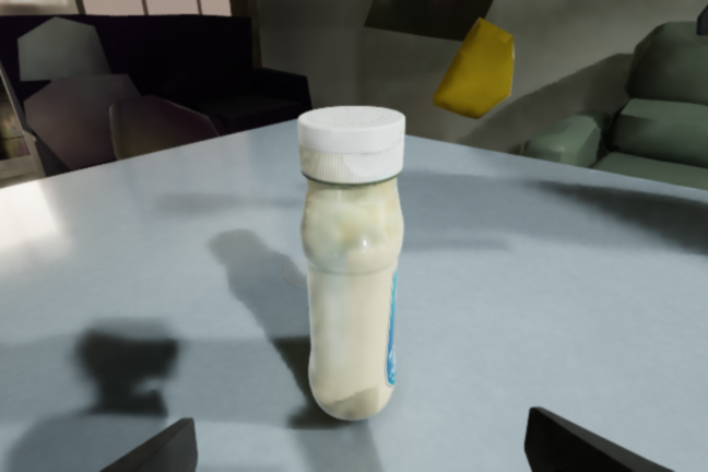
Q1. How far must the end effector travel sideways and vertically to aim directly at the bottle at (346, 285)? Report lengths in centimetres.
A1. left by 0.3 cm, then up by 1.9 cm

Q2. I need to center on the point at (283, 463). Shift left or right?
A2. left

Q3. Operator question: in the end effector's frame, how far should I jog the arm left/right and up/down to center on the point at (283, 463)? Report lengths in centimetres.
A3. left by 3.0 cm, then down by 6.2 cm

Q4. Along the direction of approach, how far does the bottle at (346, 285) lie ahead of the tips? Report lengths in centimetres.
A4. around 5.5 cm

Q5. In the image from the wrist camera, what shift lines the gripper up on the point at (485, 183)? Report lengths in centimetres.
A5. right by 16.2 cm, then up by 1.2 cm

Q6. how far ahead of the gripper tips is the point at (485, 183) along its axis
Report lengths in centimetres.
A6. around 37.2 cm

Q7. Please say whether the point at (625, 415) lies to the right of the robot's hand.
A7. yep

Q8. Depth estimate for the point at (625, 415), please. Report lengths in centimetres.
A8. around 19.2 cm

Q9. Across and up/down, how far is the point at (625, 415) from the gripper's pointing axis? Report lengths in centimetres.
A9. right by 13.0 cm, then down by 5.5 cm

